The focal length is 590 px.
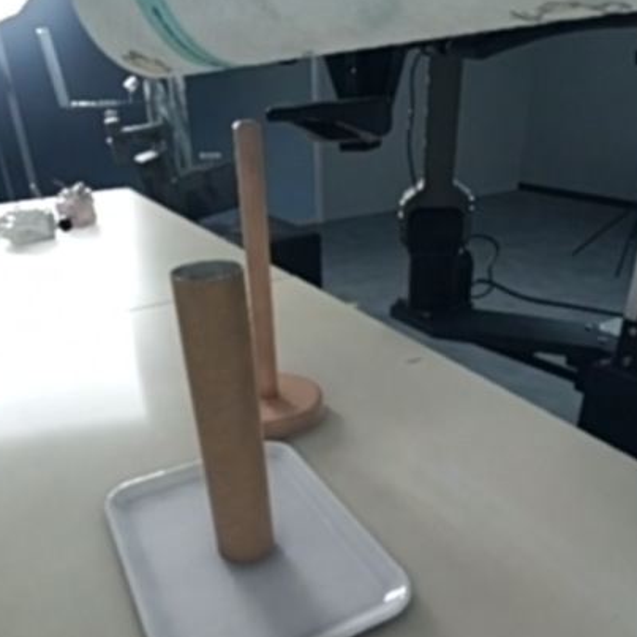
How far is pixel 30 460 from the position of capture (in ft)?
2.049

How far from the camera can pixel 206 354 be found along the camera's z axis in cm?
40.0

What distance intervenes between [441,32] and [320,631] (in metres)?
0.382

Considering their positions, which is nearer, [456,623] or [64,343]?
[456,623]

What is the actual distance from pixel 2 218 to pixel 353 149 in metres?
1.428

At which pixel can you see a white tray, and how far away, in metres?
[207, 618], 0.418 metres

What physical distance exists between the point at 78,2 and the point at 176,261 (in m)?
1.078

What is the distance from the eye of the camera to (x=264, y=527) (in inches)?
18.35

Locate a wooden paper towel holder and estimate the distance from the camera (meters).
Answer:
(299, 407), 0.674 meters

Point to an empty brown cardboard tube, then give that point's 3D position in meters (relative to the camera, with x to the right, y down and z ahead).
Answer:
(214, 342), at (-0.071, 0.018, 0.397)

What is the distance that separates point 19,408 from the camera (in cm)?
73.4

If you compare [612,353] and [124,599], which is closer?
[124,599]

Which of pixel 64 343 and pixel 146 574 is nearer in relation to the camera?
pixel 146 574

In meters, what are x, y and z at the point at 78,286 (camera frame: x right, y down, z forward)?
(-0.484, -0.057, 1.194)

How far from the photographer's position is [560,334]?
815 mm

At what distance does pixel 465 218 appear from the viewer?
839 millimetres

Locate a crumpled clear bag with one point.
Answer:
(40, 222)

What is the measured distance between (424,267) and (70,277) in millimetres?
779

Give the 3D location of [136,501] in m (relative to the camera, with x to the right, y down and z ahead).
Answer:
(-0.177, 0.179, 0.551)

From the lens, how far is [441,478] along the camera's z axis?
1.895ft

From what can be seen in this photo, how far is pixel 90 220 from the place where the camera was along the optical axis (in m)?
1.693
